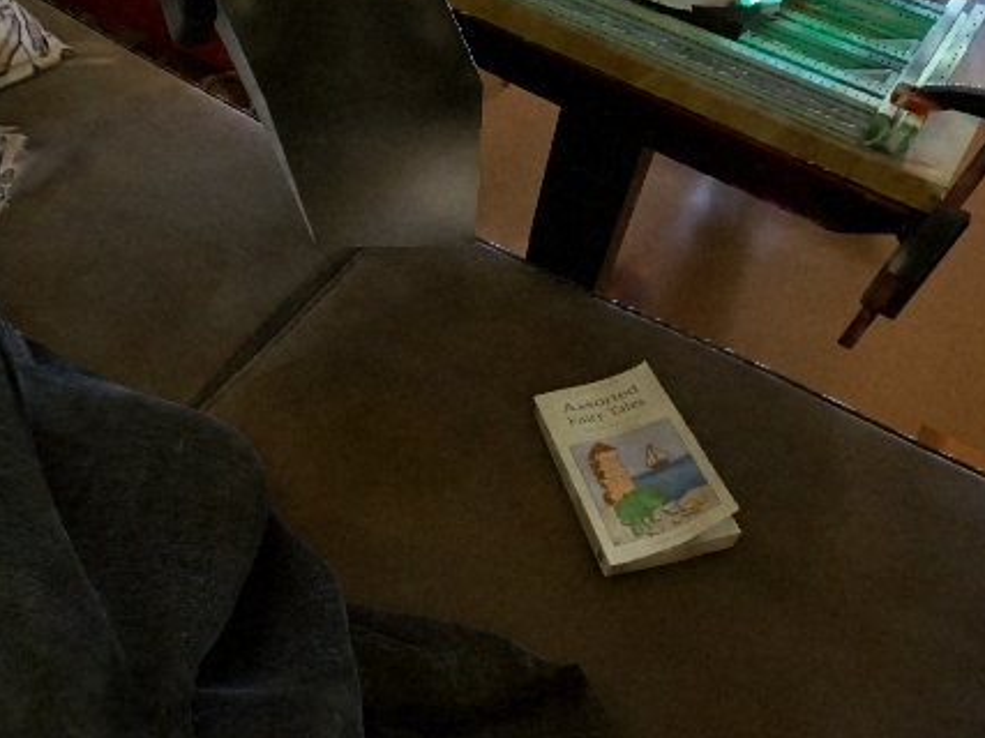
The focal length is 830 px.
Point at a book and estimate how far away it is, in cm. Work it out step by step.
Pixel: (637, 476)
Edges: (601, 381), (678, 560)
Size in the image = √((678 − 601)² + (560 − 381)²) = 195 px
Actual size ≈ 19.5 cm
Depth = focal length × actual size ÷ size in the image = 830 × 19.5 ÷ 195 = 83.0 cm
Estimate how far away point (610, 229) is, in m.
0.926
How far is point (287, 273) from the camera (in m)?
0.990
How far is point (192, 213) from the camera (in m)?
1.006
